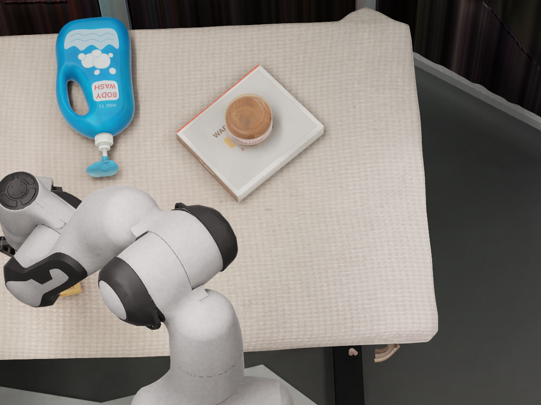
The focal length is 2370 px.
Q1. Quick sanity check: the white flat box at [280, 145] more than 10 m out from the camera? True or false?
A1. False

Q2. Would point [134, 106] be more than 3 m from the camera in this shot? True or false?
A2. True

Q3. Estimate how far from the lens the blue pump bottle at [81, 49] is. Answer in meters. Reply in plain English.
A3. Depth: 4.23 m.

